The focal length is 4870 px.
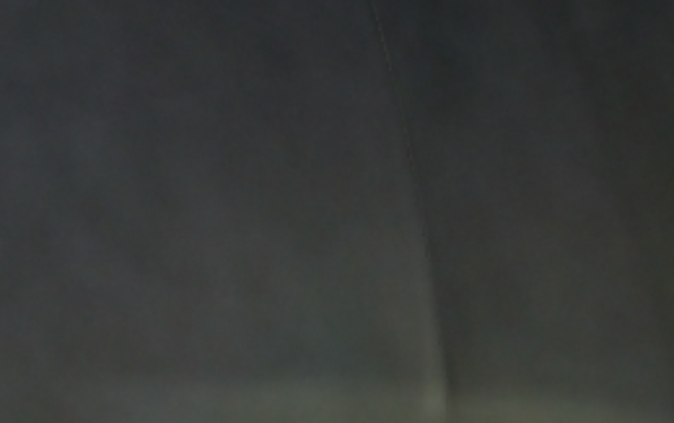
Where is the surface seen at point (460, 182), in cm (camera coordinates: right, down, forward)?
(6.0, -1.4, 237.1)

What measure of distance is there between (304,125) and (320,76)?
30mm

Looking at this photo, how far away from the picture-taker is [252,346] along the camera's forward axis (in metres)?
2.50

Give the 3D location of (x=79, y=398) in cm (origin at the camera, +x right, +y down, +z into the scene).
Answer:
(-13.7, 9.9, 259.0)

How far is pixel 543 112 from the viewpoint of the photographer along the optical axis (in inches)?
90.99

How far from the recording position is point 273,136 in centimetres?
246.2

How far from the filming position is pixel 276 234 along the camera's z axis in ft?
8.12

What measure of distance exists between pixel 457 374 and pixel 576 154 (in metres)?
0.15

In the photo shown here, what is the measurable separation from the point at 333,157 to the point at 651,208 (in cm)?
23.9

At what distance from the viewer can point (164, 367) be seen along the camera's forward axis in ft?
8.34

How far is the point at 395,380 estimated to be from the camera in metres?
2.43

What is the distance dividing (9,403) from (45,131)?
163 millimetres

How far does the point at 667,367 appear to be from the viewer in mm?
2261

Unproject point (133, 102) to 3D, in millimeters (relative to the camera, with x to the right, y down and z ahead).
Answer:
(-105, -56, 2518)

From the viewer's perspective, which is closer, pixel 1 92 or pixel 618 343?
pixel 618 343

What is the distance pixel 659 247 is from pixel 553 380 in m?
0.12

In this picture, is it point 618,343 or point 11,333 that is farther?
point 11,333

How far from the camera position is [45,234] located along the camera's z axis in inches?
101.68

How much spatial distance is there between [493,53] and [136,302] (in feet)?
1.01

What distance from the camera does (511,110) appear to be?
233.1 centimetres
